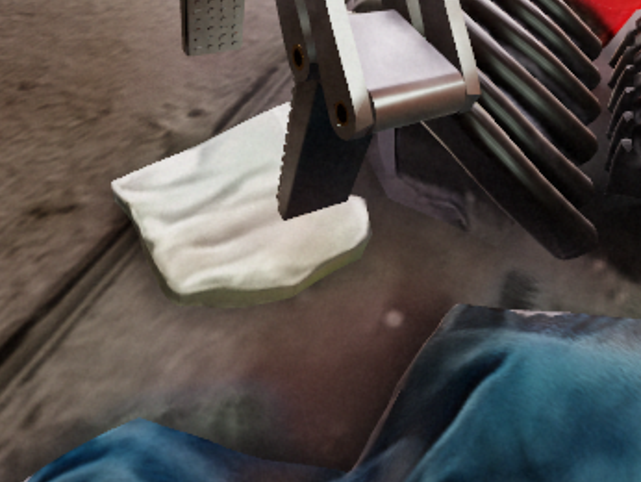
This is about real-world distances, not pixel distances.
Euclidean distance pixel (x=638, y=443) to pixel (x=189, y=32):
7.7 inches
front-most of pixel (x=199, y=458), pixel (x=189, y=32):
Pixel (x=199, y=458)
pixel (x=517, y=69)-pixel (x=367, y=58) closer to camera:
Pixel (x=367, y=58)
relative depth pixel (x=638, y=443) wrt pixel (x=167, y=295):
-2.6 inches
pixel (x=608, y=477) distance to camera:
5.9 inches
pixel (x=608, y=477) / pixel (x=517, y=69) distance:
6.5 inches
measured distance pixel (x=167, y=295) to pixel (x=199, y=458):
2.7 inches
